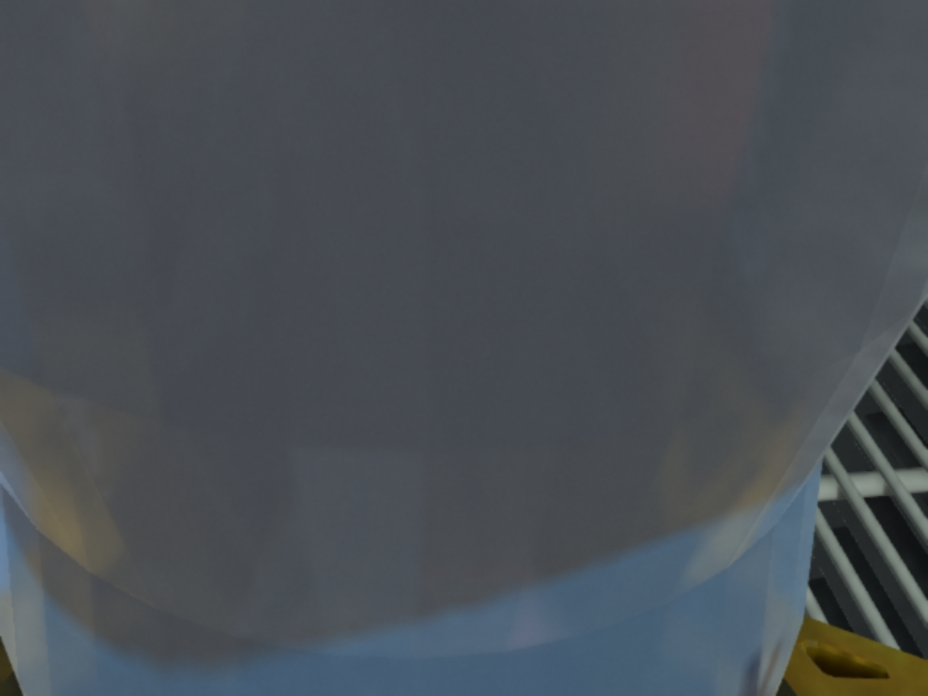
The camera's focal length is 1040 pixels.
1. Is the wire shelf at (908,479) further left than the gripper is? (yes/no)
no
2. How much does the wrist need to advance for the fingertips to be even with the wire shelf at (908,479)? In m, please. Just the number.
0.097
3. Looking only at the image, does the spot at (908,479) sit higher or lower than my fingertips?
higher
